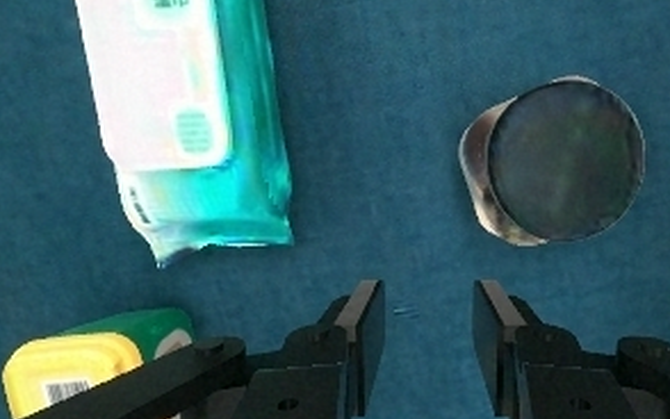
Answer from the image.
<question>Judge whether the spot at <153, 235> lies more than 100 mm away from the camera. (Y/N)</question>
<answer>Y</answer>
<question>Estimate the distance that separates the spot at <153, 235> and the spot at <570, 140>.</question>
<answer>about 251 mm</answer>
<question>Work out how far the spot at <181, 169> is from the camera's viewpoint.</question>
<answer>about 239 mm</answer>
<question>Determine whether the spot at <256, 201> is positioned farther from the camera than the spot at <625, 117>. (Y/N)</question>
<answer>Y</answer>
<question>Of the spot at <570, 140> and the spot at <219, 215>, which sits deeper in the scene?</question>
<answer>the spot at <219, 215></answer>
